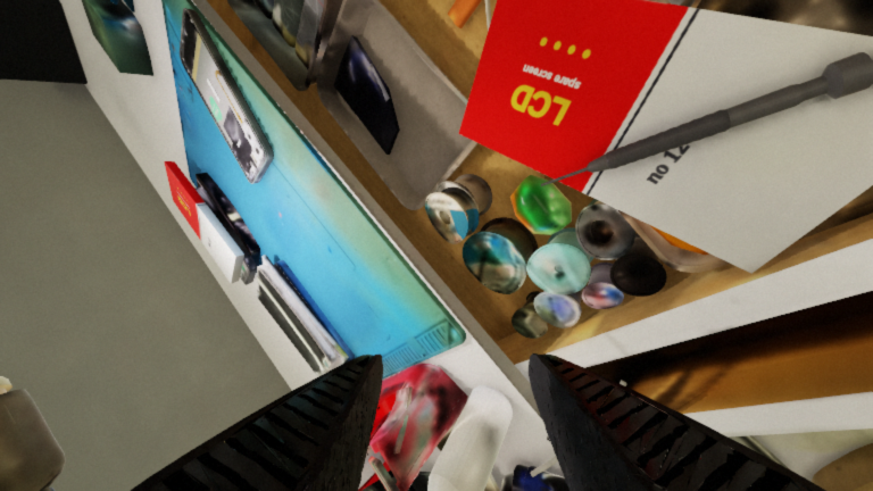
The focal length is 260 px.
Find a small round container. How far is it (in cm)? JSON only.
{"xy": [612, 232], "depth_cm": 17.4}
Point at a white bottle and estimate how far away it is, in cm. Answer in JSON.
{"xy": [476, 442], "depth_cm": 18.1}
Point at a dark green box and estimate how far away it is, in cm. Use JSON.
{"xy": [126, 42], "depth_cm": 33.6}
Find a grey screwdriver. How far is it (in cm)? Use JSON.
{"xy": [845, 76], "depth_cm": 9.1}
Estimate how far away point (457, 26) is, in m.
0.206
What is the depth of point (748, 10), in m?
0.116
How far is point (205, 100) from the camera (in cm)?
29.3
